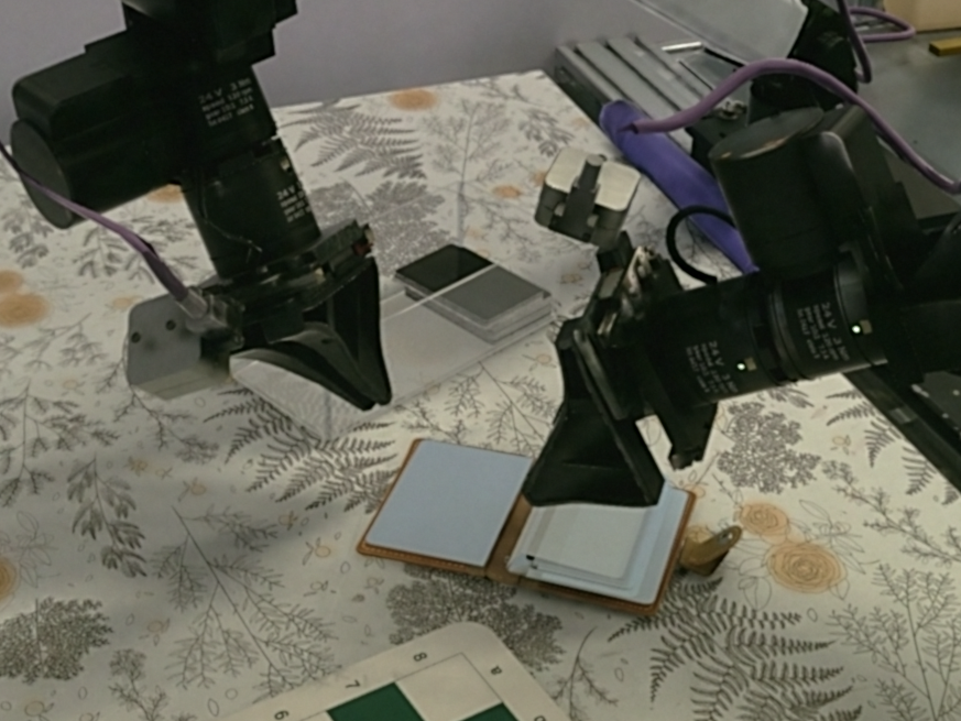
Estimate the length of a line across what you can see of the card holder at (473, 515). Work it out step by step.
Real span ~ 16.3 cm
Opposite edges: (389, 487), (679, 550)
Span in pixels = sqrt((679 - 389)**2 + (550 - 487)**2) = 297 px
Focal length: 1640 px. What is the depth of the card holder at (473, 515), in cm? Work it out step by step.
Depth = focal length * real span / span in pixels = 1640 * 16.3 / 297 = 90.0 cm
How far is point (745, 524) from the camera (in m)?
0.89
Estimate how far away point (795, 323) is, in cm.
75.5
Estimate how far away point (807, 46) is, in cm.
110.5
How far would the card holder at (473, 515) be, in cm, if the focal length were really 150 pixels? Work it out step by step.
Depth = focal length * real span / span in pixels = 150 * 16.3 / 297 = 8.2 cm
